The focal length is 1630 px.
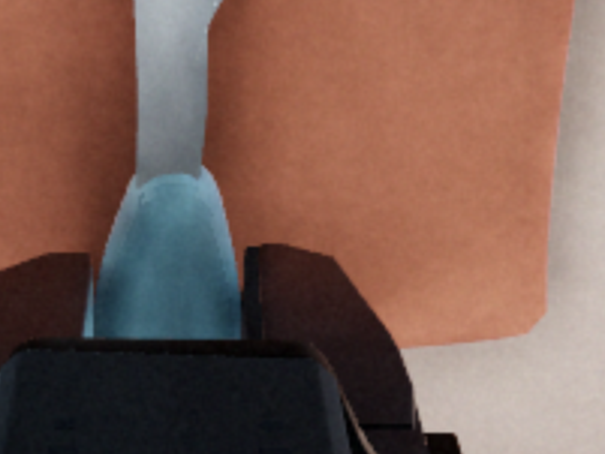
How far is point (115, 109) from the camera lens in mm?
207

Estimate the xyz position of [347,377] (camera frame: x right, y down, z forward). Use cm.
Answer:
(0.5, 1.6, 17.3)

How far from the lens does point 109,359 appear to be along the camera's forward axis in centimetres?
13.5

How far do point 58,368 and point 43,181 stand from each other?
82 mm

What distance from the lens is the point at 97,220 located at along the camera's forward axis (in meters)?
0.215

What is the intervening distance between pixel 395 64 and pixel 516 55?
15mm

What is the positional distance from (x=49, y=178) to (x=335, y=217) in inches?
1.50

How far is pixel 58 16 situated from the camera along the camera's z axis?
0.201 metres

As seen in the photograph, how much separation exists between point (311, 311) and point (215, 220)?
20 millimetres

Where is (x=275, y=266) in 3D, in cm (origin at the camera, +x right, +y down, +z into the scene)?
(-0.3, 0.5, 19.8)

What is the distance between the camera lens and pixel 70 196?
213mm

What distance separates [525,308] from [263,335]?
0.057 m

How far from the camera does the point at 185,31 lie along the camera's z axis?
188mm

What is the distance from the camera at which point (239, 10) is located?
0.203 meters

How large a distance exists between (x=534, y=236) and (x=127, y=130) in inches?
2.20

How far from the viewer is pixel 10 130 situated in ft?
0.681

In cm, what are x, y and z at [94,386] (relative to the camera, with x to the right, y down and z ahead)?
(-1.7, 1.3, 13.1)

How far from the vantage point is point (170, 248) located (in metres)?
0.196
